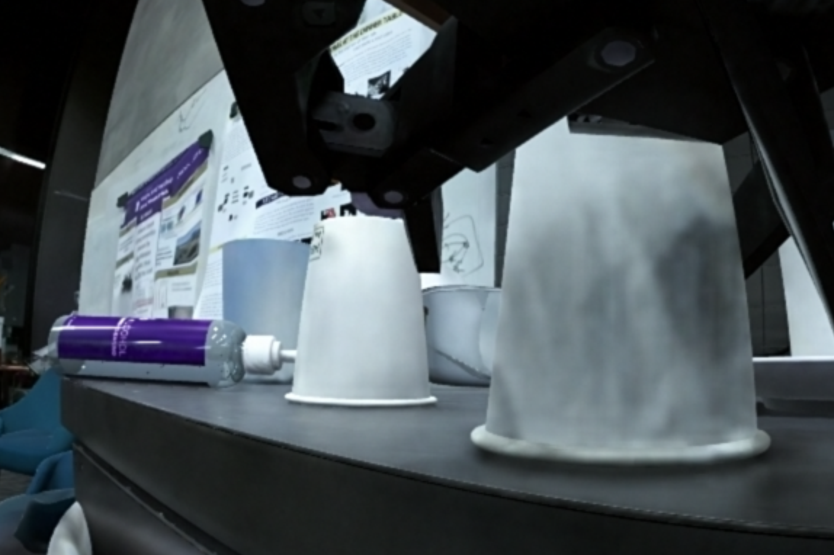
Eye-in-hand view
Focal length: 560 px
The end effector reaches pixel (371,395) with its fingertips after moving 3.2 inches to the left, 0.8 inches down and 3.8 inches forward.
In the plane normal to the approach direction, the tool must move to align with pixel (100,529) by 9.3 inches to the left and 3.8 inches down.
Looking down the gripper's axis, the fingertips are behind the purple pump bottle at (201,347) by 6.7 inches.
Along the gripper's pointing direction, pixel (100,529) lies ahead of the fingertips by 4.5 inches.
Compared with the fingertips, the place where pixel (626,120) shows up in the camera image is higher.
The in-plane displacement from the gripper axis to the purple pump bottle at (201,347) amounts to 8.4 inches to the left and 1.1 inches up.
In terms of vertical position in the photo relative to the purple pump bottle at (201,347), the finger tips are further up.
